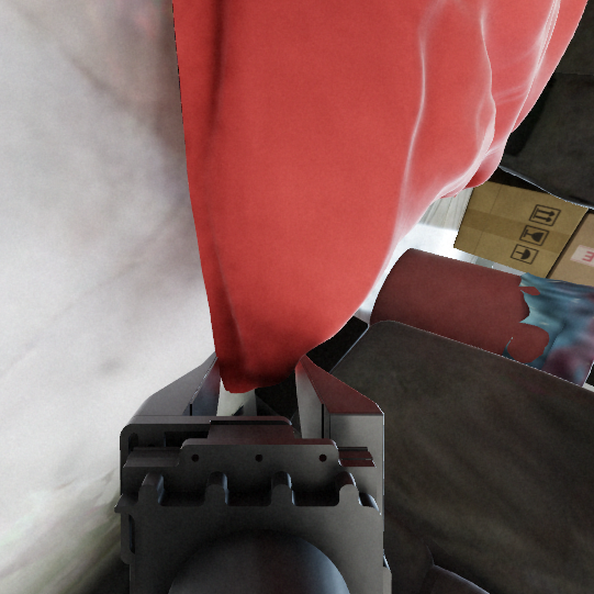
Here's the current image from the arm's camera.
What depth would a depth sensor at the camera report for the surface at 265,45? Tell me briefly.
Estimated at 9.7 cm.

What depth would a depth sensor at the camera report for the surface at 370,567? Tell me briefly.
Estimated at 11.2 cm.

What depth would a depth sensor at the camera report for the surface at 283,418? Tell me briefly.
Estimated at 12.4 cm.

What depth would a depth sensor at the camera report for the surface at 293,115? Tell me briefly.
Estimated at 10.7 cm.

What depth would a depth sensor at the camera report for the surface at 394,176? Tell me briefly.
Estimated at 12.2 cm.

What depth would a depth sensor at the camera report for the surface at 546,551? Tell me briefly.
Estimated at 29.2 cm.

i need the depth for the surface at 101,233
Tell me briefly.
16.2 cm from the camera.

